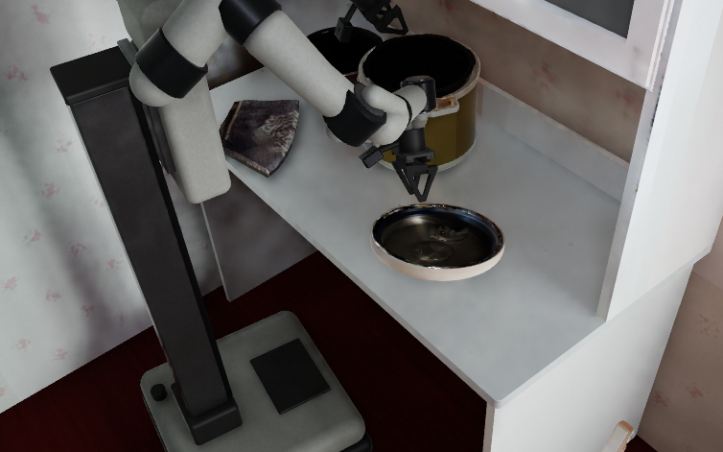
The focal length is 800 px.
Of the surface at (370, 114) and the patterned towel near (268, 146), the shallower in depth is the surface at (370, 114).
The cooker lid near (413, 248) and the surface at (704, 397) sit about 0.8 m from each other.
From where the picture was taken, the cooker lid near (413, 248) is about 1.6 m away.
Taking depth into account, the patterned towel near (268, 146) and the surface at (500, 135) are 0.6 m apart.
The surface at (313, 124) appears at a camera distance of 2.0 m.
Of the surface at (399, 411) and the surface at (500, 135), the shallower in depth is the surface at (500, 135).
